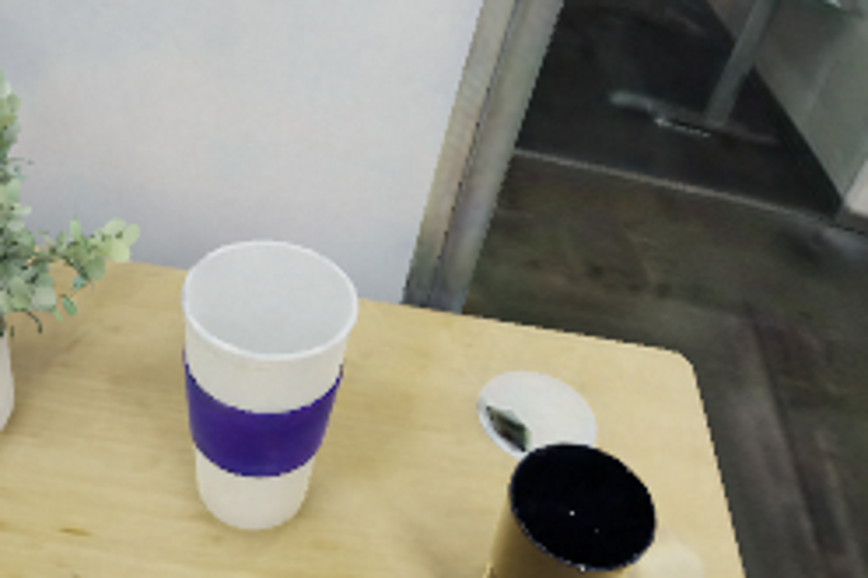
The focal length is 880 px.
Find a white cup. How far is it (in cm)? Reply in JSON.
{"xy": [264, 383], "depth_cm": 40.0}
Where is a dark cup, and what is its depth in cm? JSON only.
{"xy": [579, 499], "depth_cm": 47.3}
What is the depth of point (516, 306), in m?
2.02
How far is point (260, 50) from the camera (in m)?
0.58
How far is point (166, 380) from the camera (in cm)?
55.8
